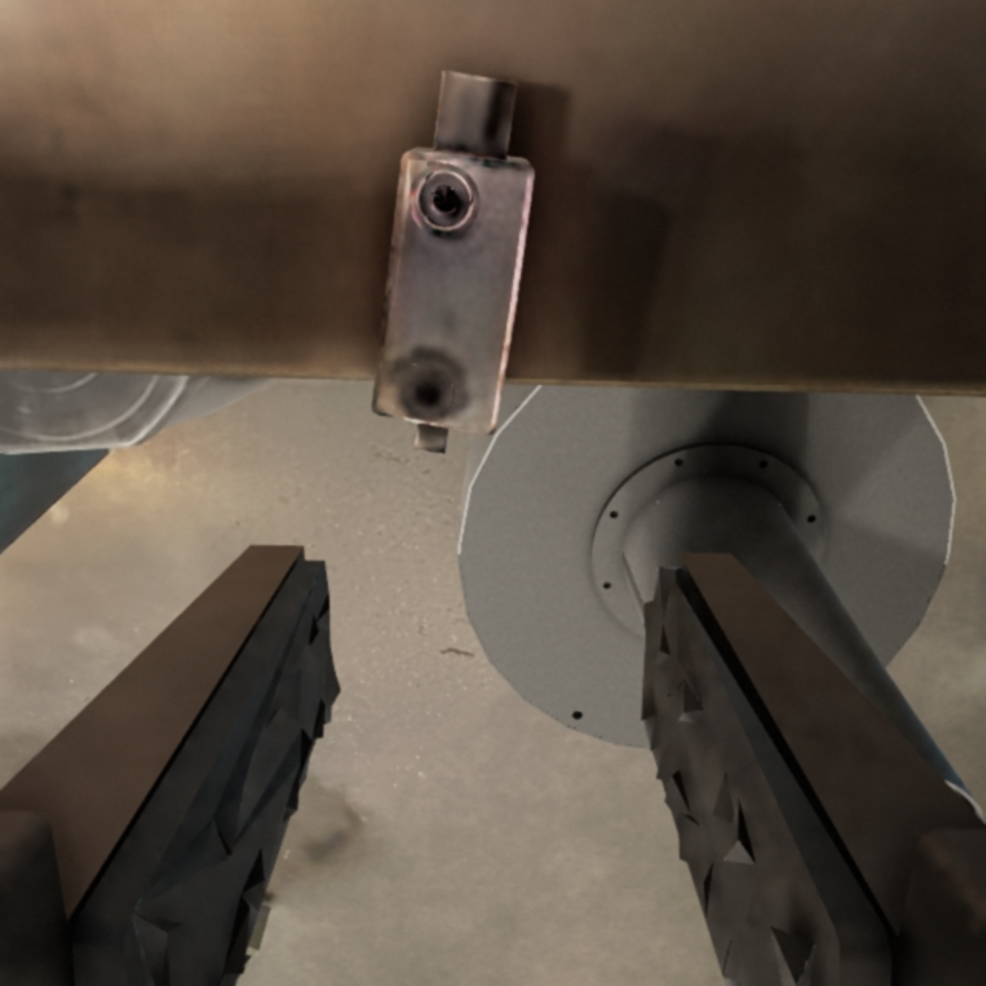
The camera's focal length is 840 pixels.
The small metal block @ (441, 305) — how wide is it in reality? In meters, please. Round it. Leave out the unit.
0.02
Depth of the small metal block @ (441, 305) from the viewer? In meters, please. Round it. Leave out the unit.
0.12
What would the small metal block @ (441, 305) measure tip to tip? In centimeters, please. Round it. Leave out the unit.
5
